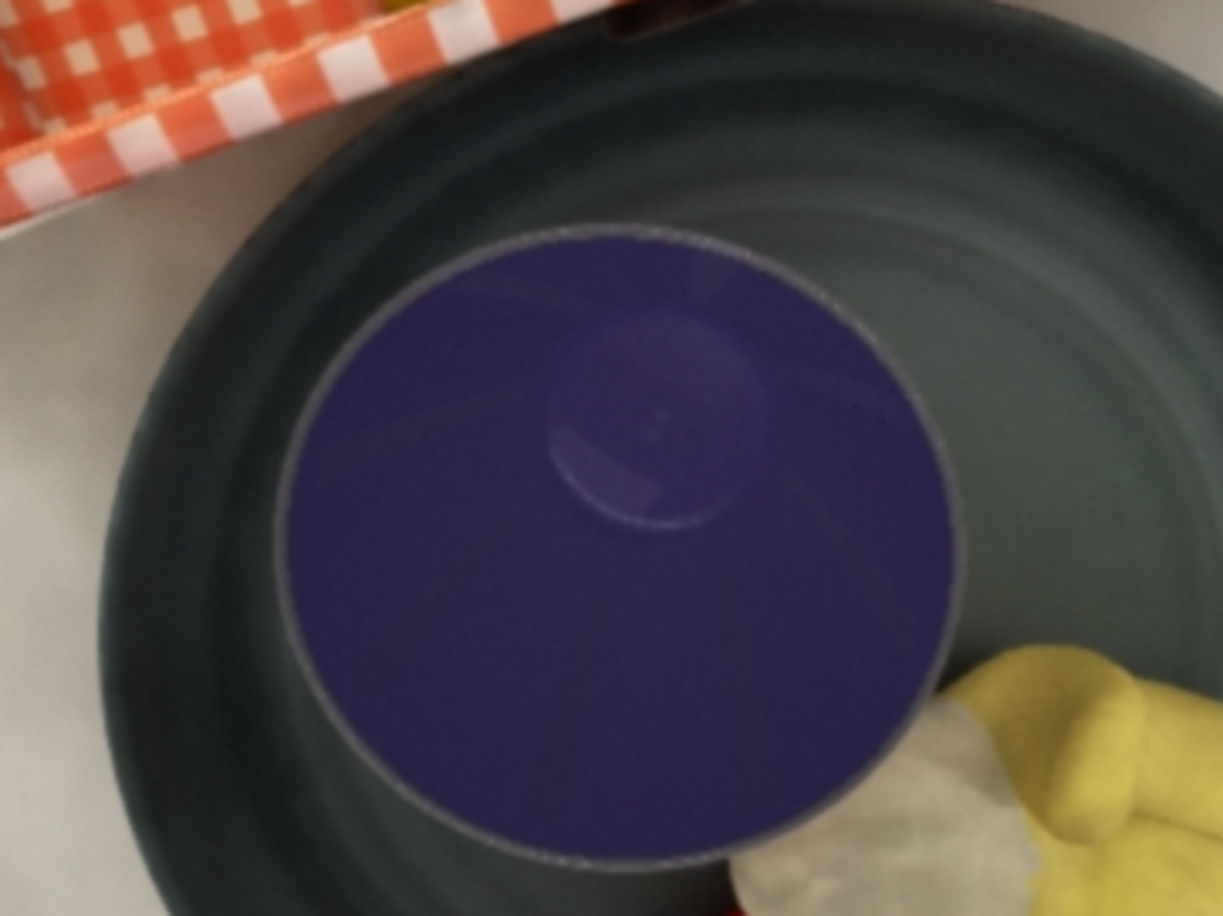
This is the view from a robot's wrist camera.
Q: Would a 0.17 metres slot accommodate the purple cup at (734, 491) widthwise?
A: Yes.
